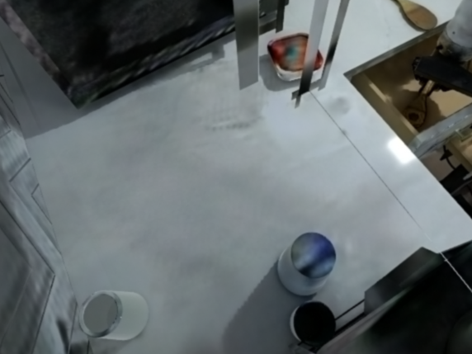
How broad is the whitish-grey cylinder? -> 6.3 cm
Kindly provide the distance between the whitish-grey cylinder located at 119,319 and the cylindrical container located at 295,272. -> 23.6 cm
